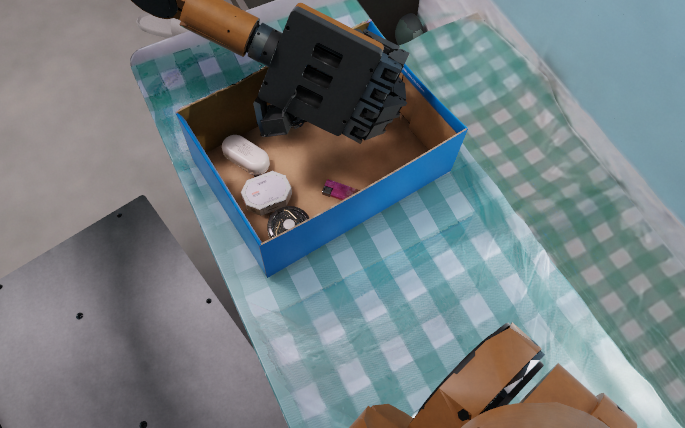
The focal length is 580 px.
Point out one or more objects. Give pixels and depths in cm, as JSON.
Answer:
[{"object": "white octagonal container", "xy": [257, 190], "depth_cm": 81.7}]

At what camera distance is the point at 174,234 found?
156.4 cm

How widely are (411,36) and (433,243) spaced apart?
1122 mm

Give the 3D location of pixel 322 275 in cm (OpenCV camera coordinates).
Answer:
(-2.7, 8.3, 78.9)

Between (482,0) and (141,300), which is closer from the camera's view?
(141,300)

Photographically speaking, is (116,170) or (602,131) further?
(116,170)

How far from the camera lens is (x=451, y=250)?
0.81m

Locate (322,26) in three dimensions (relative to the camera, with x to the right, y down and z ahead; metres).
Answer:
(-0.023, -0.218, 0.677)

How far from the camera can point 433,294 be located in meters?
0.78

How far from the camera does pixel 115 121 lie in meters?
1.73

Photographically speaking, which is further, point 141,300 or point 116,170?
point 116,170

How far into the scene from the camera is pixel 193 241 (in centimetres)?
155.5

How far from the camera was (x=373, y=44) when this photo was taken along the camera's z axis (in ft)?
2.29

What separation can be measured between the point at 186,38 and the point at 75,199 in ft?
2.71

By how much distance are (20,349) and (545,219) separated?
1.02 meters

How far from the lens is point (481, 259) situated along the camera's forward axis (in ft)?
2.63

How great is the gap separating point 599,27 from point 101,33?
1.50 meters

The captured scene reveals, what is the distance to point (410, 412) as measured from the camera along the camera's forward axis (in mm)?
709
